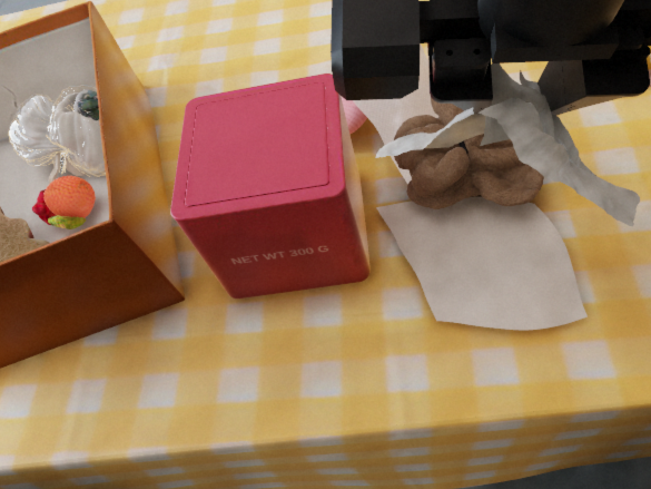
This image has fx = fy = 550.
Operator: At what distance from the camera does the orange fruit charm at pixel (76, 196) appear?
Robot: 497 millimeters
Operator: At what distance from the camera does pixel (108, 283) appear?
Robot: 409 millimeters
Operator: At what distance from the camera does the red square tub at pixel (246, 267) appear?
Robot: 407 millimeters
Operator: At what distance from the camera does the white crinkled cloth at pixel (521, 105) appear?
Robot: 262 millimeters
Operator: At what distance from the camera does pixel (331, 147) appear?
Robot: 363 millimeters
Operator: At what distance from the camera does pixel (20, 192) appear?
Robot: 564 millimeters
